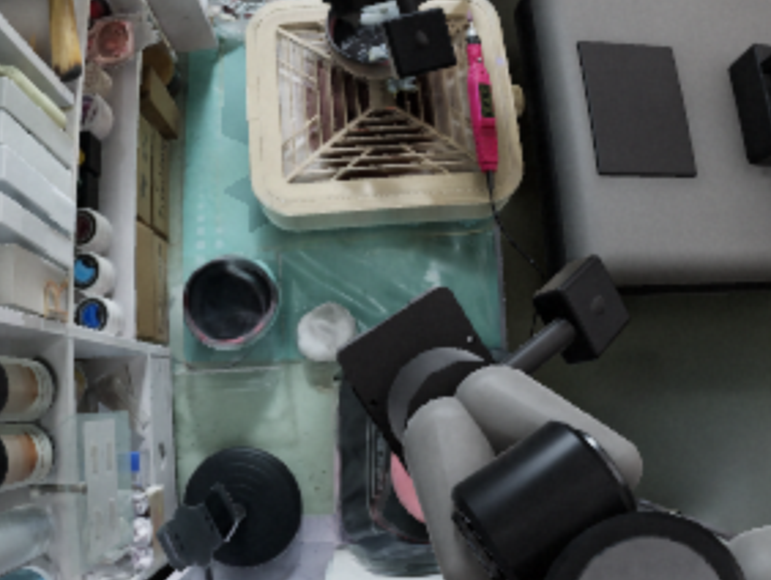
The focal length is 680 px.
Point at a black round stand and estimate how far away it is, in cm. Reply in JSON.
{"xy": [231, 491], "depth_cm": 60.6}
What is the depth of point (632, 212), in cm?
82.5
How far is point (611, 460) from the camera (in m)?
0.222
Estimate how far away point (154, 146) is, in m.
0.604
